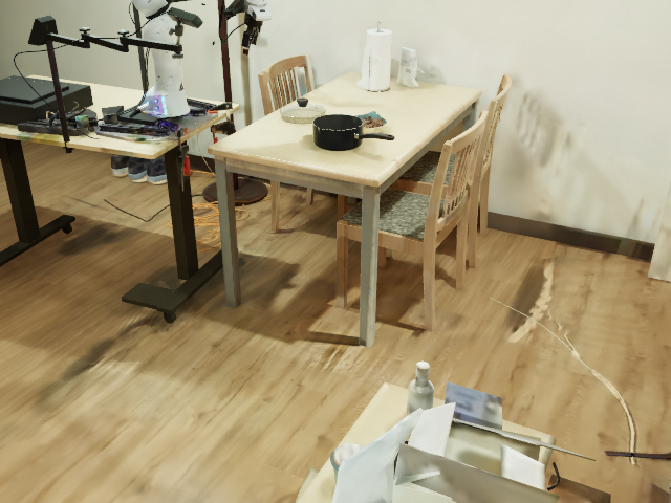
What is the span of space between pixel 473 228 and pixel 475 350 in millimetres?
724

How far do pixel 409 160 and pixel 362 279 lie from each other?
535mm

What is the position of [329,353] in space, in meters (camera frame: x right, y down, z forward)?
(-0.024, 0.423, 3.047)

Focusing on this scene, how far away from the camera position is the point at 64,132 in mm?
2867

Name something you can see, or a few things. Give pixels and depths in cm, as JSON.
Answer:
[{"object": "white bag", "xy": [406, 71], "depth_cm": 372.4}, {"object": "glass lid", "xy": [295, 109], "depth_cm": 327.0}, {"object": "chair", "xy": [416, 226], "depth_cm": 310.2}, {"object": "white paper towel roll", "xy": [379, 67], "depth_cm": 361.4}, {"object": "black pot", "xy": [351, 134], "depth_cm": 291.5}]

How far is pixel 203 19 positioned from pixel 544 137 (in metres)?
2.06

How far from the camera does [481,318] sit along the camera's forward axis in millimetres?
3285

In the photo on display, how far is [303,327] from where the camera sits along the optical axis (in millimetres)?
3215

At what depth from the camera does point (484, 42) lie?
3.65 metres

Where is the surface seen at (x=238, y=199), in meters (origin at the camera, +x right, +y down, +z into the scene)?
(-0.570, -0.305, 4.334)

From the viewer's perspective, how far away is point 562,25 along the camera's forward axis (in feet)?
11.34

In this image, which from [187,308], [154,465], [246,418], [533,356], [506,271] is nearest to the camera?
[154,465]

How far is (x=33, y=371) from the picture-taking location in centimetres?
293.6

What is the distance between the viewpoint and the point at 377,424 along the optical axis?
202.1 cm

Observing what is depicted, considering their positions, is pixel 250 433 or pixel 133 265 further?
pixel 133 265

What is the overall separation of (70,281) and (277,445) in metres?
1.55

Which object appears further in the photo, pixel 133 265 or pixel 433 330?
pixel 133 265

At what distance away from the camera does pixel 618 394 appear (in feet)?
9.26
